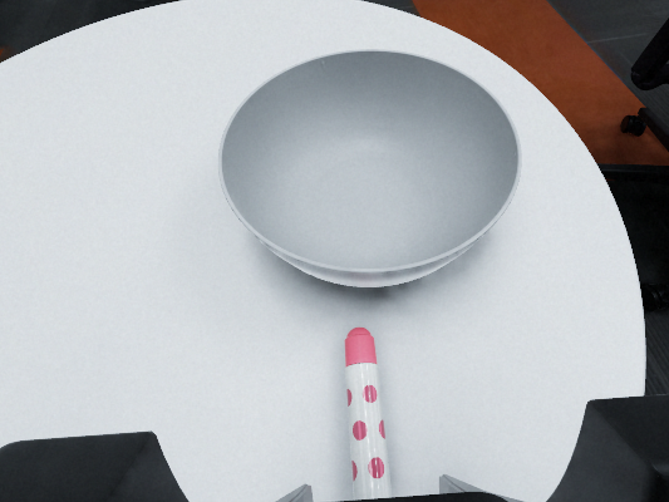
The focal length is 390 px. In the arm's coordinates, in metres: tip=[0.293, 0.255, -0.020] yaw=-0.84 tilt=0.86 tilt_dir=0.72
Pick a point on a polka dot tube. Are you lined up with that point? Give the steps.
Polka dot tube: pixel (375, 472)
Going straight down, the gripper lands at: (374, 489)
Offset right in the image ≈ 0.001 m
Offset up in the image ≈ 0.006 m
Image right, in the arm's axes = (cos(yaw), sin(yaw)) = (cos(-0.84), sin(-0.84)) = (0.667, -0.745)
Image up, in the arm's axes = (-sin(yaw), cos(yaw)) = (0.745, 0.667)
Move = offset right * image right + offset up * image up = 0.001 * (0.667, -0.745) + 0.006 * (0.745, 0.667) = (0.005, 0.003) m
Target = tip + move = (0.293, 0.255) + (0.005, 0.003) = (0.298, 0.258) m
Length of the move = sqrt(0.005^2 + 0.003^2) = 0.006 m
Lined up (within 0.02 m)? 0.006 < 0.02, so yes
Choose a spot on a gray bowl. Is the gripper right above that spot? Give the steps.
Gray bowl: pixel (436, 157)
Going straight down, the gripper lands at: (374, 489)
Offset right in the image ≈ 0.064 m
Offset up in the image ≈ 0.195 m
Image right, in the arm's axes = (cos(yaw), sin(yaw)) = (cos(-0.84), sin(-0.84)) = (0.667, -0.745)
Image up, in the arm's axes = (-sin(yaw), cos(yaw)) = (0.745, 0.667)
Move = offset right * image right + offset up * image up = 0.064 * (0.667, -0.745) + 0.195 * (0.745, 0.667) = (0.188, 0.082) m
Target = tip + move = (0.293, 0.255) + (0.188, 0.082) = (0.481, 0.337) m
Length of the move = sqrt(0.188^2 + 0.082^2) = 0.205 m
Lined up (within 0.02 m)? 0.205 >= 0.02, so no
